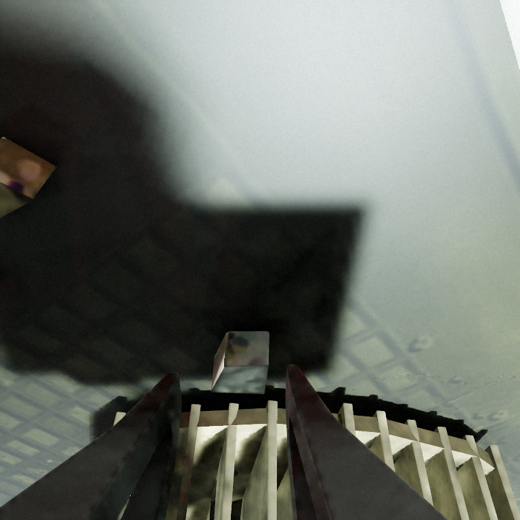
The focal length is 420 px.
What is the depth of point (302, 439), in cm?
8.9
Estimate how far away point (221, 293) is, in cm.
12.8
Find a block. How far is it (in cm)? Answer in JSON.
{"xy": [249, 372], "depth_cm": 13.1}
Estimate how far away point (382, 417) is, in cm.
15.5
